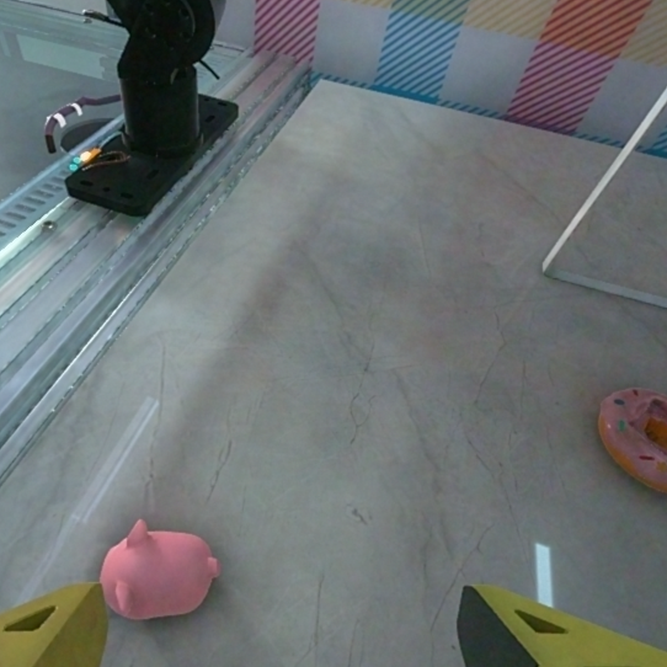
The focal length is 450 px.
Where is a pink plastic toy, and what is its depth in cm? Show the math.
Position in the image: (179, 587)
Opposite edges: (104, 559), (207, 590)
Size in pixels = sqrt((207 - 104)**2 + (590 - 559)**2) = 108 px
Physical size ~ 4.4 cm
Distance = focal length * physical size / size in pixels = 450 * 4.4 / 108 = 18.3 cm
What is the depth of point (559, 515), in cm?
23.1
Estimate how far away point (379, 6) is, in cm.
55.1
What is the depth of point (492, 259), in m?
0.36
